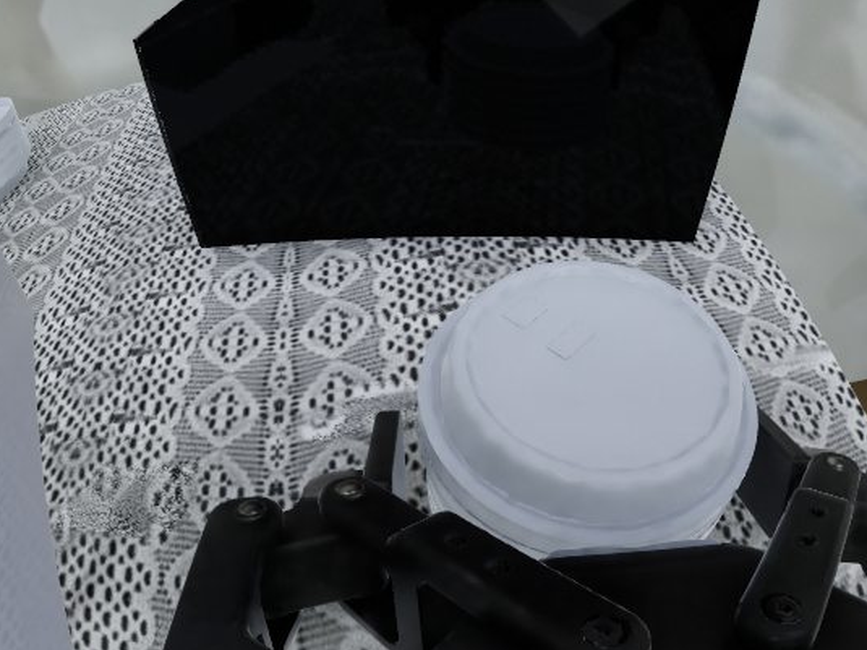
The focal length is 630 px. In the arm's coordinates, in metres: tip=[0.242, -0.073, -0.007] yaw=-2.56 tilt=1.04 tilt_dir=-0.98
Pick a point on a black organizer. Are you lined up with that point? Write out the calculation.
Black organizer: pixel (456, 15)
Where the gripper would land, going straight down: (556, 445)
Gap right in the image ~ -0.024 m
Gap up in the image ~ 0.097 m
Image right, in the arm's axes = (cos(yaw), sin(yaw)) = (cos(-2.56), sin(-2.56)) = (-0.836, -0.549)
Image up, in the arm's axes = (-sin(yaw), cos(yaw)) = (0.549, -0.836)
Move = gap right * image right + gap up * image up = -0.024 * (-0.836, -0.549) + 0.097 * (0.549, -0.836) = (0.073, -0.068) m
Goal = tip + move = (0.242, -0.073) + (0.073, -0.068) = (0.315, -0.141) m
Length of the move = sqrt(0.073**2 + (-0.068)**2) = 0.100 m
Lined up (within 0.02 m)? 0.100 >= 0.02, so no
